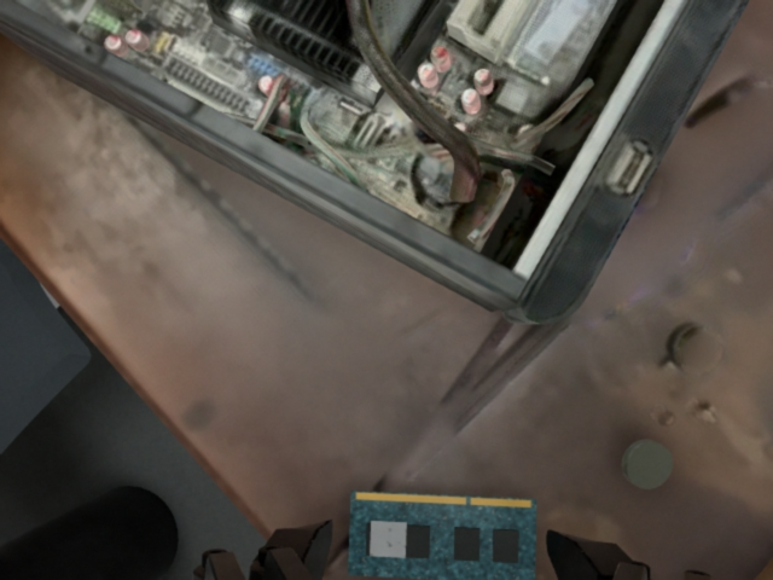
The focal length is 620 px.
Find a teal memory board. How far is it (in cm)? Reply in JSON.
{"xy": [411, 528], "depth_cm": 22.4}
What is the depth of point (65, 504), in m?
0.78
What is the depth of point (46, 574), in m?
0.53
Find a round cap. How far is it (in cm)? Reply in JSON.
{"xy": [654, 462], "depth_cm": 22.0}
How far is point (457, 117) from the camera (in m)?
0.22
